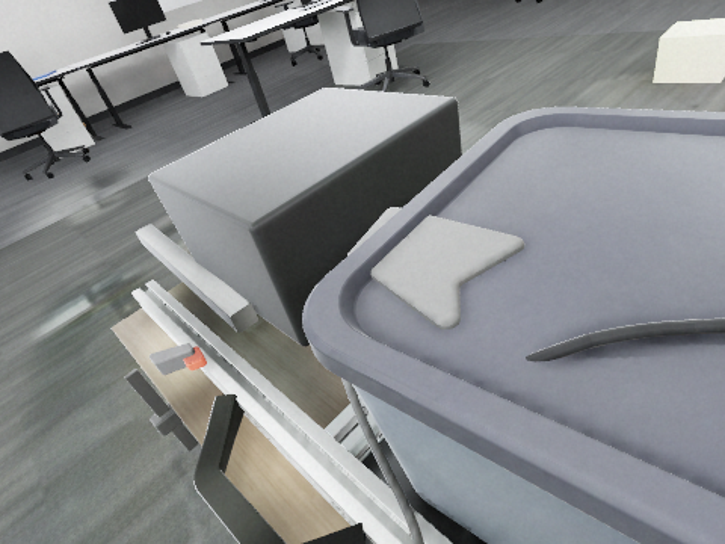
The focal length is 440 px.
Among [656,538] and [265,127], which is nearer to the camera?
[656,538]

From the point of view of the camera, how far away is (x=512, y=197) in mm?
337

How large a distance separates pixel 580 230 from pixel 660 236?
0.044m

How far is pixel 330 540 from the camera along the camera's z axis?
1.116 ft

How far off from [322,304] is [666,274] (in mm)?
197

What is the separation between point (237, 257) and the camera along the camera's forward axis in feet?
1.718

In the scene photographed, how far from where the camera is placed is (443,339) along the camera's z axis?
24.1 cm

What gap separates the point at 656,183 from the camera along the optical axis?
12.21 inches

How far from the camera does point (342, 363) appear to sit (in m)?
0.236

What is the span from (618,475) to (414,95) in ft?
1.893

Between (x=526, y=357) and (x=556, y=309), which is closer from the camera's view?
(x=526, y=357)

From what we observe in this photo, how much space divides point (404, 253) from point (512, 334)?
0.327ft

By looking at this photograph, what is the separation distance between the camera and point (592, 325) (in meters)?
0.226

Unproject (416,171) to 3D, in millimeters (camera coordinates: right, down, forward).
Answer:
(71, -134, 580)

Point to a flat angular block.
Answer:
(449, 254)

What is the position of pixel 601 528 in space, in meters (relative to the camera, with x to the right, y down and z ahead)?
(0.104, 0.112, 0.190)

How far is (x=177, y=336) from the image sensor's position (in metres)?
0.579

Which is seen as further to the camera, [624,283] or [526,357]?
[624,283]
